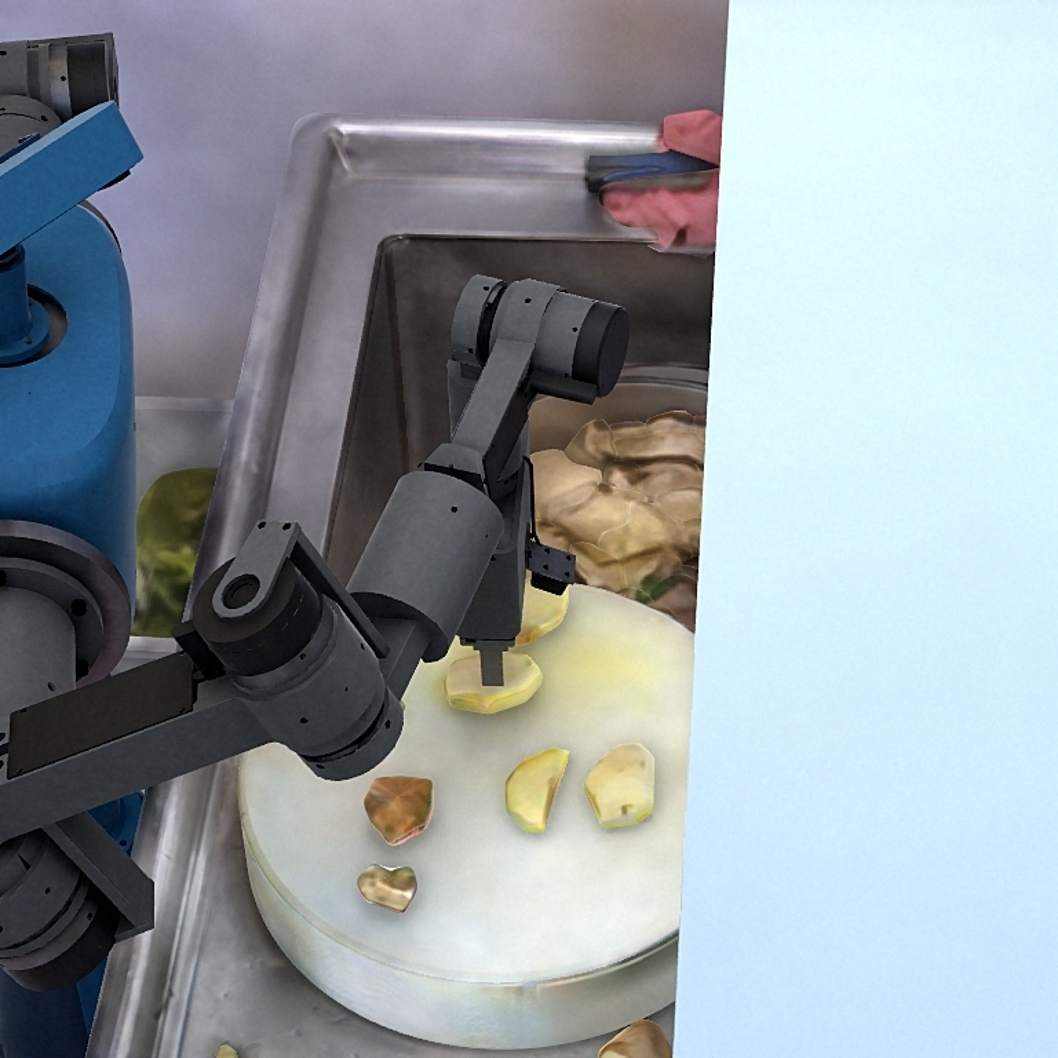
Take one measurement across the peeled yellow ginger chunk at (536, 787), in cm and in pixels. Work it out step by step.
Actual span ≈ 3.6 cm
Opposite edges: (508, 778), (556, 794)
Apparent span = √((556 − 508)² + (794 − 778)²) = 51 px
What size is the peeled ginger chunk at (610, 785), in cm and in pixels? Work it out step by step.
Actual span ≈ 4.9 cm
Opposite edges: (583, 785), (654, 785)
Apparent span = 654 − 583 = 71 px
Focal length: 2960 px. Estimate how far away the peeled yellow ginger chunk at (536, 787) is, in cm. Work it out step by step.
Distance = focal length × actual span ÷ apparent span = 2960 × 3.6 ÷ 51 = 208.9 cm
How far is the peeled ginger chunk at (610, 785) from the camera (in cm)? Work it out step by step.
Distance = focal length × actual span ÷ apparent span = 2960 × 4.9 ÷ 71 = 204.3 cm
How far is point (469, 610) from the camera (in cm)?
198.1
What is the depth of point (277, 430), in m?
2.438
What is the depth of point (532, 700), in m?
2.134
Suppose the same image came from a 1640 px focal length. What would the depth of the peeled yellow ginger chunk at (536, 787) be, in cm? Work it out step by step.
Distance = focal length × actual span ÷ apparent span = 1640 × 3.6 ÷ 51 = 115.8 cm
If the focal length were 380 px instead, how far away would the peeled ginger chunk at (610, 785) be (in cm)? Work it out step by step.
Distance = focal length × actual span ÷ apparent span = 380 × 4.9 ÷ 71 = 26.2 cm
